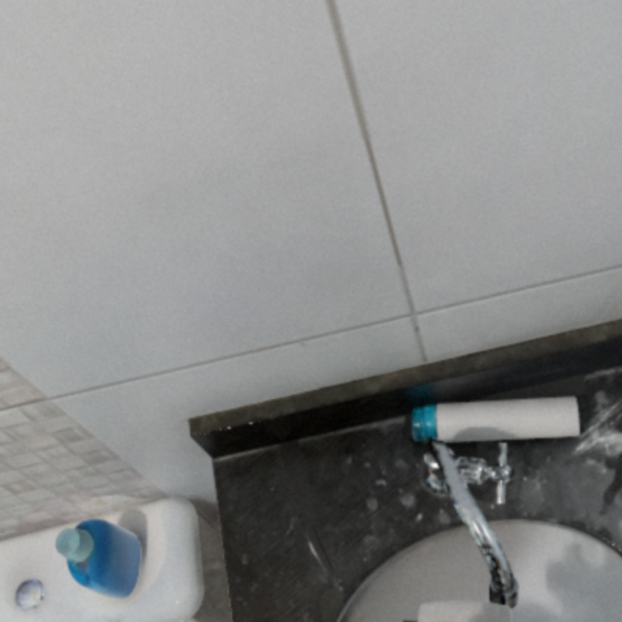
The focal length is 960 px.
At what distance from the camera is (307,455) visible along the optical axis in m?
1.037

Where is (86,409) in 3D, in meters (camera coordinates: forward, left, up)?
(0.944, 0.215, -0.094)

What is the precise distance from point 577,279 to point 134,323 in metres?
0.393

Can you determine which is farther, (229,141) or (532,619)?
(532,619)

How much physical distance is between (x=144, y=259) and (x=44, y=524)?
0.614 meters

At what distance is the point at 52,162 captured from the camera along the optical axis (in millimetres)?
612

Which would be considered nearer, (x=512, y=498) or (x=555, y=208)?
(x=555, y=208)

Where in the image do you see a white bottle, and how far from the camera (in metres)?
(470, 423), 0.974 metres

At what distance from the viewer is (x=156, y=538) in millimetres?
1169

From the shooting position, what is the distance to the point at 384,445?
102.4 cm

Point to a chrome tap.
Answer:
(470, 471)

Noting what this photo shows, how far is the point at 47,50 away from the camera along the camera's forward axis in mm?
527

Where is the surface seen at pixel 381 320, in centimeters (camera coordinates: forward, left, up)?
(87.2, -6.4, -0.8)

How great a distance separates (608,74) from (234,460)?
1.999 feet

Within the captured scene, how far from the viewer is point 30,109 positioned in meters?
0.567

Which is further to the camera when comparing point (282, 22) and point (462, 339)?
point (462, 339)

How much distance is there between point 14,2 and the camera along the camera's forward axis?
494 millimetres

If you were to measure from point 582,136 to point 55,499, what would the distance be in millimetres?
768

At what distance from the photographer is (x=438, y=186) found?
27.41 inches

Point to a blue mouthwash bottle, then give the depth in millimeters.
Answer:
(116,552), 1092 millimeters
